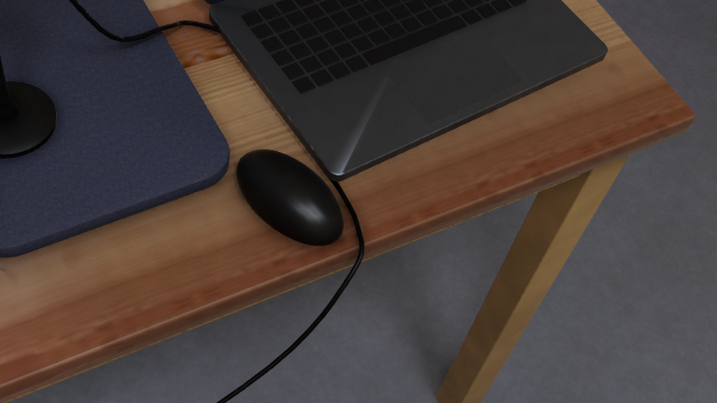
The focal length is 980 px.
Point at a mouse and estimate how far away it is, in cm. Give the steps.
Location: (311, 208)
Opposite edges: (240, 158), (340, 236)
Span in the image = sqrt((340 - 240)^2 + (236 - 158)^2) = 127 px
Actual span: about 10.6 cm
Distance = focal length * actual span / span in the image = 980 * 10.6 / 127 = 81.8 cm
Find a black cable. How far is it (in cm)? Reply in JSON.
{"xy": [327, 310], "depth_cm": 78.1}
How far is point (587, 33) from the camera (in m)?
0.945
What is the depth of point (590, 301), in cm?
169.8
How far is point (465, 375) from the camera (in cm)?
141.0
